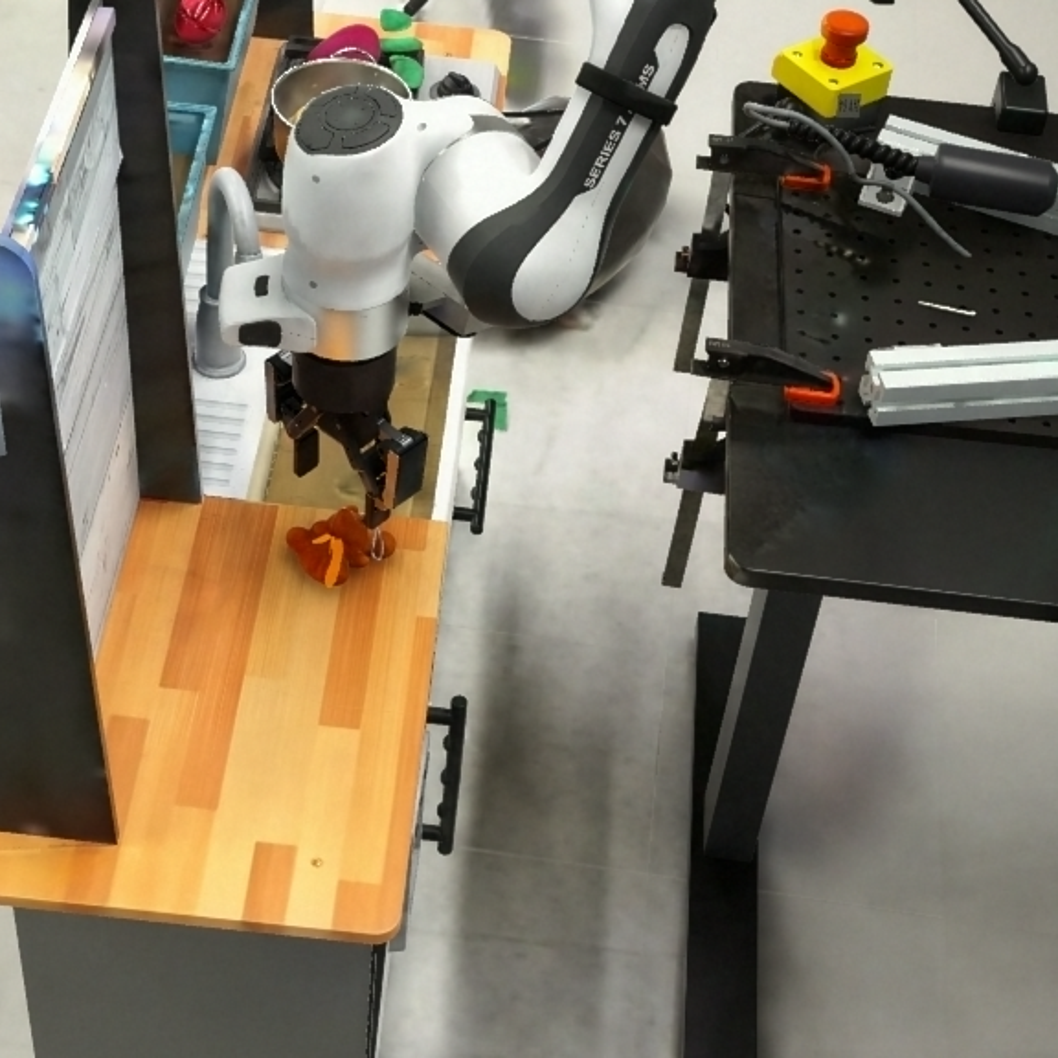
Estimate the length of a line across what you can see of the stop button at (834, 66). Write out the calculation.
Actual size ≈ 9.3 cm
Edge pixels: (785, 49), (888, 86)
Size in pixels = √((888 - 785)² + (86 - 49)²) = 109 px
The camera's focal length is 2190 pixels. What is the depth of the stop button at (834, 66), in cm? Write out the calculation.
Depth = focal length × actual size / size in pixels = 2190 × 9.3 / 109 = 186.9 cm
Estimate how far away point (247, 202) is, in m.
1.685
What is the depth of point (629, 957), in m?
2.153
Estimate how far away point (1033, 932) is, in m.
2.197
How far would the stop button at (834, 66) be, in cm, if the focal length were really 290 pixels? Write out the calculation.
Depth = focal length × actual size / size in pixels = 290 × 9.3 / 109 = 24.7 cm
